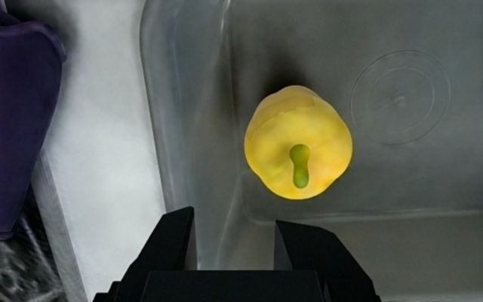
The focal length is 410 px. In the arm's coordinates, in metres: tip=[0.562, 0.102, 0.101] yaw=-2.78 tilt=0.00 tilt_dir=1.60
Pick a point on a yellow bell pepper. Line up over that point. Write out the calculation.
Yellow bell pepper: at (305, 143)
Where the gripper would land: (239, 125)
Gap right in the image ~ 0.030 m
Gap up in the image ~ 0.011 m, after correcting for the viewing angle (in raw pixels, the point is below the landing spot)
Image right, in the arm's axes = (cos(yaw), sin(yaw)) = (cos(-2.78), sin(-2.78)) = (-0.935, -0.354)
Image up, in the arm's axes = (-sin(yaw), cos(yaw)) = (0.354, -0.935)
Move = gap right * image right + gap up * image up = 0.030 * (-0.935, -0.354) + 0.011 * (0.354, -0.935) = (-0.024, -0.021) m
Target = tip + move = (0.562, 0.102) + (-0.024, -0.021) = (0.538, 0.081) m
Length of the move = sqrt((-0.024)**2 + (-0.021)**2) = 0.032 m
Lined up to begin with (within 0.02 m)? 0.032 >= 0.02, so no
